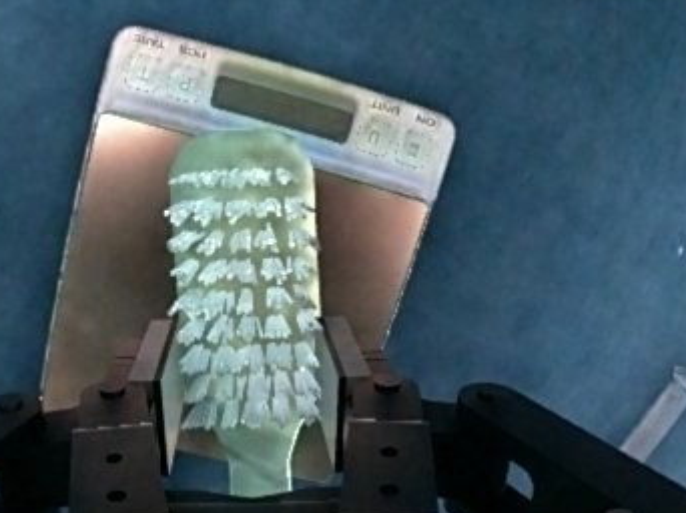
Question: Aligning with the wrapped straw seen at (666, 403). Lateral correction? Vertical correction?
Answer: Lining up the fingers on the wrapped straw seen at (666, 403) means moving them 6.4 in to the right and 1.8 in down.

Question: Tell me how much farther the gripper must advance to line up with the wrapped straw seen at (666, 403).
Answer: The fingertips would draw even with the wrapped straw seen at (666, 403) after a forward move of 1.8 in.

